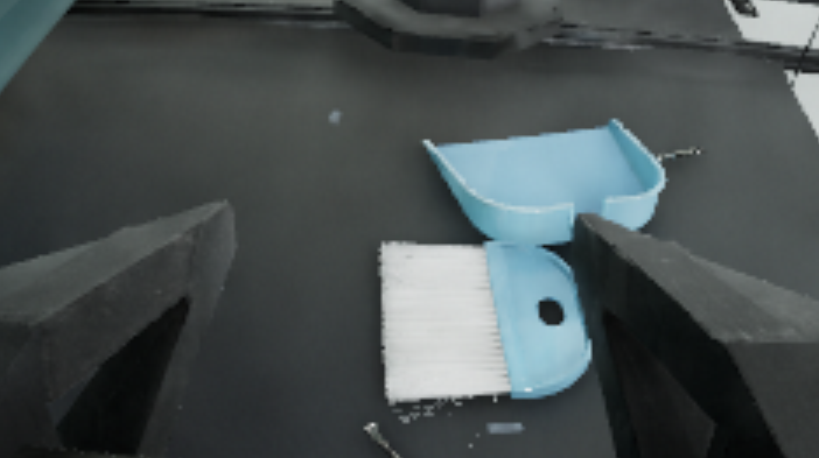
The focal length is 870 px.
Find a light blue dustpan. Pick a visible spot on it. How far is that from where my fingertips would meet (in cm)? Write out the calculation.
Where the fingertips would meet: pixel (401, 236), depth: about 16.4 cm
Light blue dustpan: pixel (516, 183), depth: about 61.5 cm
Forward = object depth - fingertip depth = 61.5 - 16.4 = 45.1 cm
Right of the fingertips: about 5.3 cm
Down from the fingertips: about -1.1 cm
Total distance = sqrt(forward^2 + right^2 + down^2) = sqrt(45.1^2 + 5.3^2 + (-1.1)^2) = 45.4 cm
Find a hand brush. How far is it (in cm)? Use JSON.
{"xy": [481, 305], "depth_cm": 51.0}
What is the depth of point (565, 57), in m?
0.771
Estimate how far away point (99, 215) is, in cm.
55.9
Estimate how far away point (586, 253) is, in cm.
15.6
